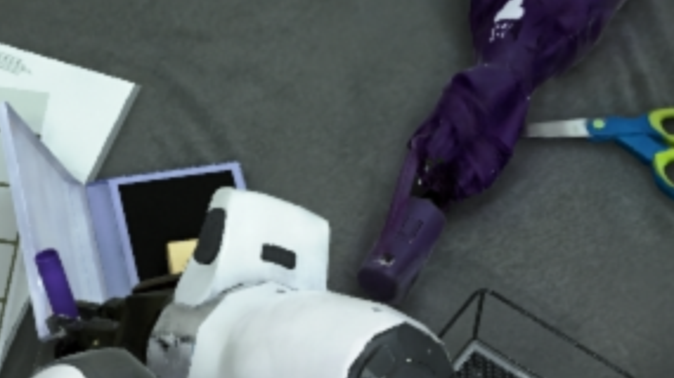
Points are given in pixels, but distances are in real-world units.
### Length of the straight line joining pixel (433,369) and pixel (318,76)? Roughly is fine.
~0.7 meters

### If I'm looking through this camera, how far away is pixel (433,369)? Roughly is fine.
The depth is 1.0 meters.

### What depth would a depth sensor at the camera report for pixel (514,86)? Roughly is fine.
About 1.6 meters from the camera.

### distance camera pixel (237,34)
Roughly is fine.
Depth: 1.7 meters.

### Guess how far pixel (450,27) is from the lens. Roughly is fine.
It's about 1.7 meters away.

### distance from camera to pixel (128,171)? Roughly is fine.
The depth is 1.6 meters.

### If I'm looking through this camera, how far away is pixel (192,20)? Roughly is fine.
Its depth is about 1.7 meters.

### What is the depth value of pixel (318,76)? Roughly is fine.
Its depth is about 1.7 meters.

